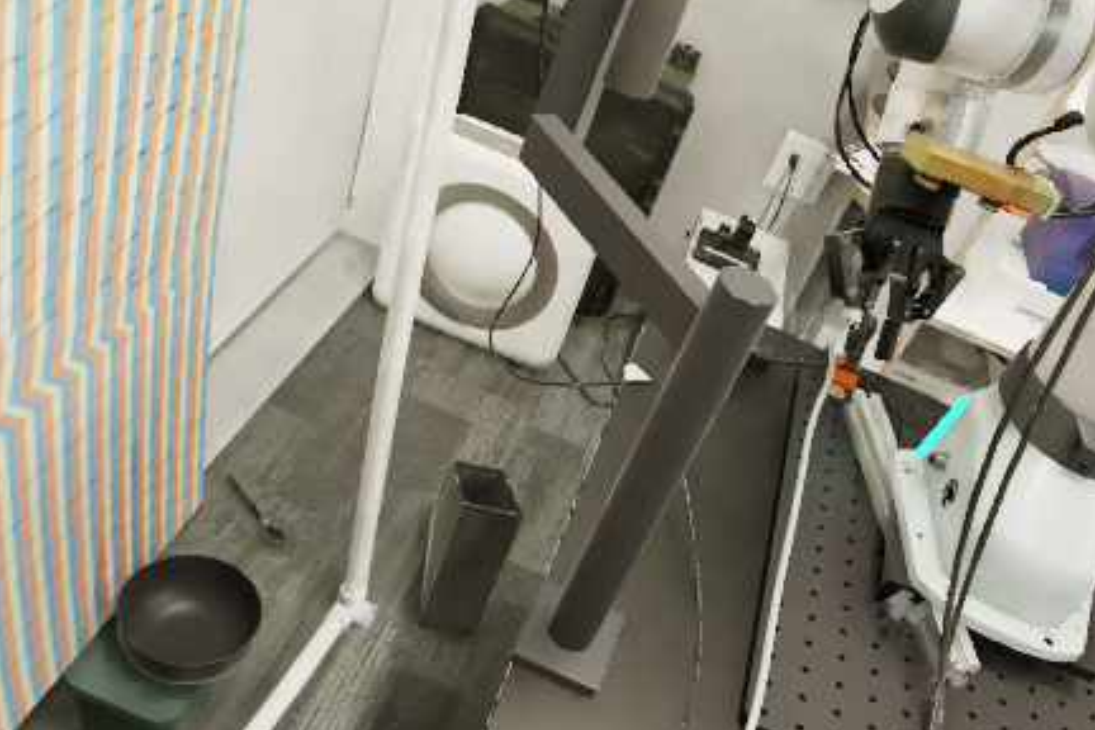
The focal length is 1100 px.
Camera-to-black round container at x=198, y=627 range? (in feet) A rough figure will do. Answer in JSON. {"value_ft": 5}
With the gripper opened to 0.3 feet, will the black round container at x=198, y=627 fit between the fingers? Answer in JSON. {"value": false}
